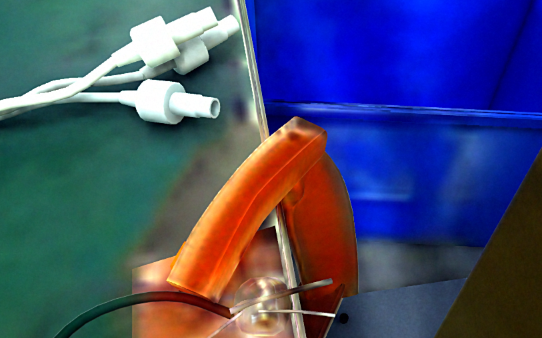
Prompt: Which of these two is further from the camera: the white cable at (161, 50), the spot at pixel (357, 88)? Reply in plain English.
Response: Looking at the white cable at (161, 50) and the spot at pixel (357, 88), the one further back is the spot at pixel (357, 88).

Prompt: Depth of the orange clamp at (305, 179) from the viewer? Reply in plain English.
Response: The orange clamp at (305, 179) appears at a camera distance of 23.8 cm.

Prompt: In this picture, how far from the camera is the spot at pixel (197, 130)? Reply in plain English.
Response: The estimated depth of the spot at pixel (197, 130) from the camera is 25.9 cm.

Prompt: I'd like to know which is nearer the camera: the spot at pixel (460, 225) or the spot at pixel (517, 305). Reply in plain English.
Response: Between the spot at pixel (460, 225) and the spot at pixel (517, 305), the lens is nearest to the spot at pixel (517, 305).

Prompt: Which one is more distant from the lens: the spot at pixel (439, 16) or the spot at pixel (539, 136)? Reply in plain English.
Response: Seen from the camera, of the spot at pixel (439, 16) and the spot at pixel (539, 136) the further one is the spot at pixel (439, 16).

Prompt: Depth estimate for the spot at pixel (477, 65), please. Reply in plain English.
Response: In this image, the depth of the spot at pixel (477, 65) is roughly 118.0 cm.

